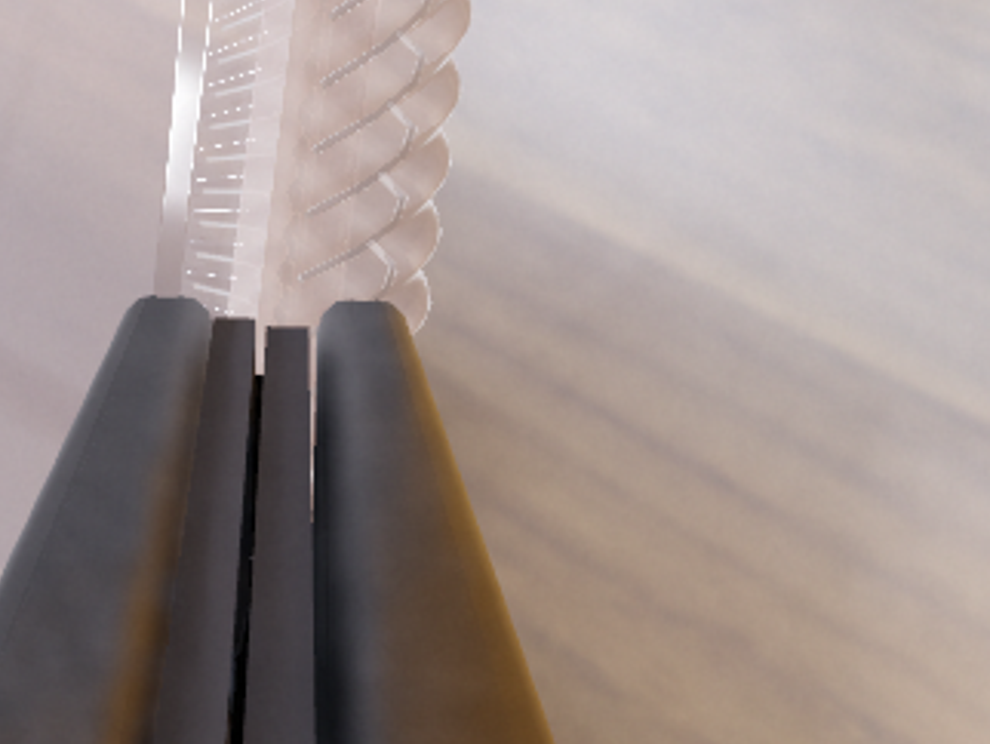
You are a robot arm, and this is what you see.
Input: What lateral and vertical jog brings the TCP onto the line toward the spot at pixel [681, 730]?
Output: right 3.8 centimeters; down 5.4 centimeters
Input: Depth estimate for the spot at pixel [877, 284], please.
Output: approx. 16.7 centimeters
Input: How much does the wrist need to advance for the fingertips to be even with the spot at pixel [681, 730]?
Output: approx. 7.5 centimeters
Input: Which way, and how far, should the hand shift sideways to be centered on the spot at pixel [877, 284]?
Output: right 5.3 centimeters
